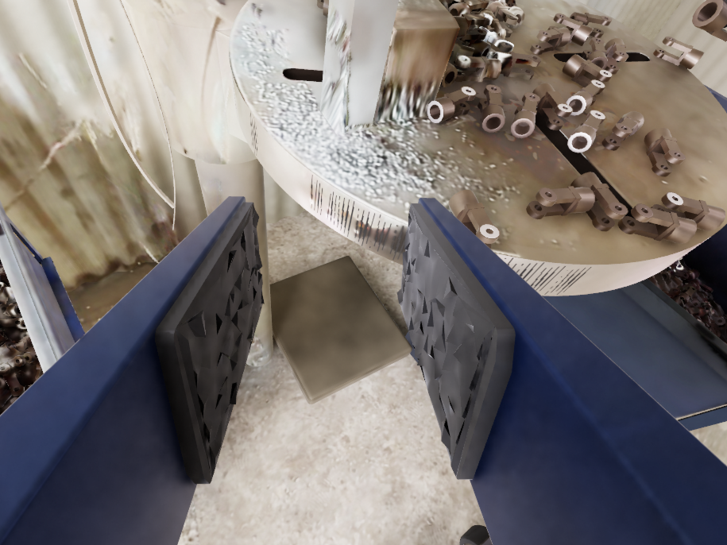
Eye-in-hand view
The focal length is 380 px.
gap between jaw tips and the metal fitting at pixel (713, 17)?
A: 0.262 meters B: 0.182 meters
Answer: A
the move, not forward, that aims the claw at point (53, 351)?
A: left 0.251 meters, then down 0.177 meters B: right 0.251 meters, then up 0.177 meters C: right 0.251 meters, then down 0.177 meters D: left 0.251 meters, then up 0.177 meters
Answer: A
What's the forward offset of point (53, 351) from the fingertips along the tool axis?
A: 0.113 meters B: 0.202 meters C: 0.063 meters D: 0.035 meters
Answer: B
What's the camera depth reading for point (622, 220)?
A: 0.212 meters B: 0.114 meters
Answer: A
How far must I push the gripper forward so the fingertips line up with point (572, 236)?
A: 0.110 meters B: 0.337 meters C: 0.193 meters
Answer: A
Could you work out how far sideways the hand needs to shift to line up with point (622, 220)?
A: right 0.161 meters B: left 0.161 meters
Answer: A
